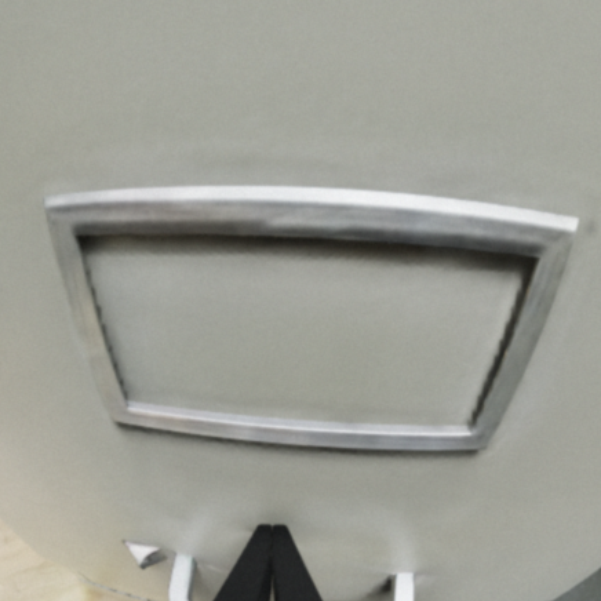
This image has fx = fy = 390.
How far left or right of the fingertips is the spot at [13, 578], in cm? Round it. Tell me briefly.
Probably 28 centimeters to the left.
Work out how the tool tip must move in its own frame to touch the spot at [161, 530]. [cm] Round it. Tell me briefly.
Should be 4 centimeters to the left, 1 centimeter down and 1 centimeter forward.
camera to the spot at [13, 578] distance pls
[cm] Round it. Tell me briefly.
The camera is 27 centimeters from the spot at [13, 578].
